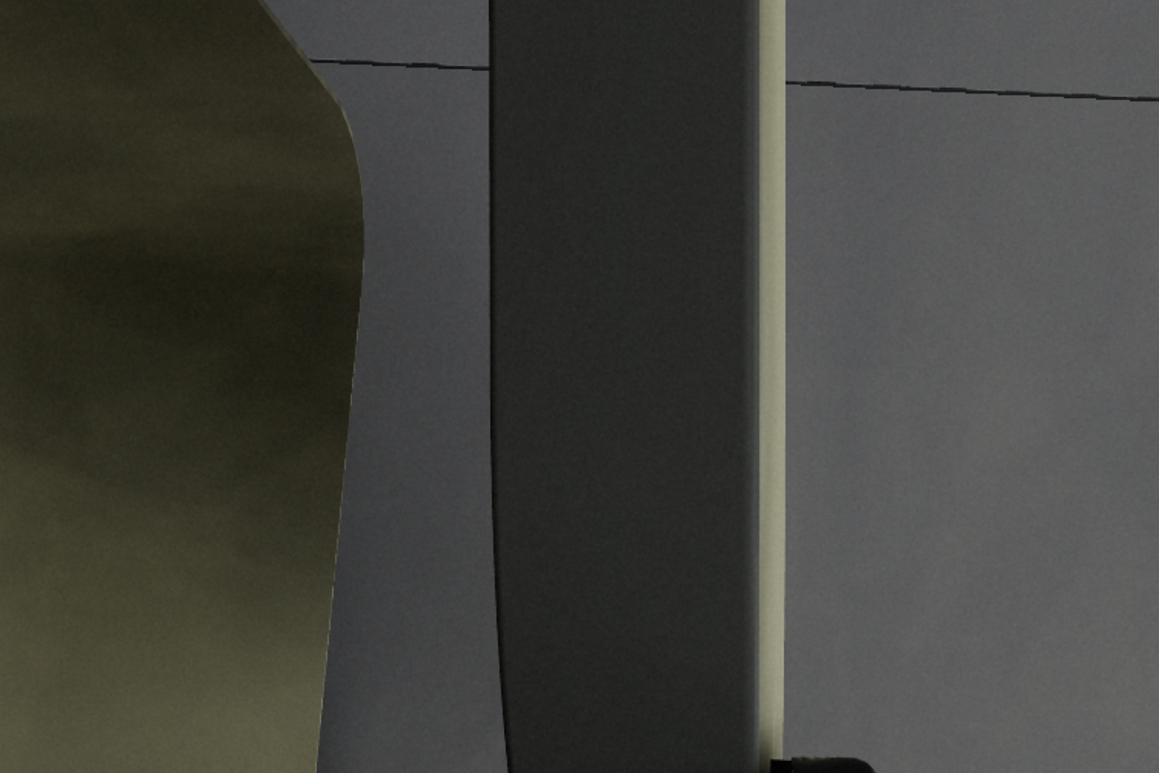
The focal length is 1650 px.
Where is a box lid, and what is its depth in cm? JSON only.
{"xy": [604, 452], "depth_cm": 9.2}
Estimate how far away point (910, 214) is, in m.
0.640
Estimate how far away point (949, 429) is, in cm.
57.6
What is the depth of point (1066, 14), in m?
0.713
